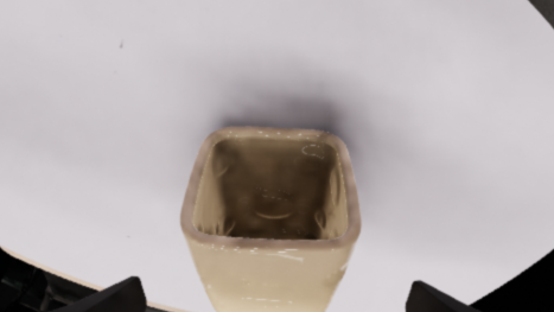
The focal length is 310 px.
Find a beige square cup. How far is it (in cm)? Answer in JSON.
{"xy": [284, 218], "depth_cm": 23.8}
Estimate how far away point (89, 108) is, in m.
0.177
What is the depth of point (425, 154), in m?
0.193
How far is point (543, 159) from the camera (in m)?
0.187
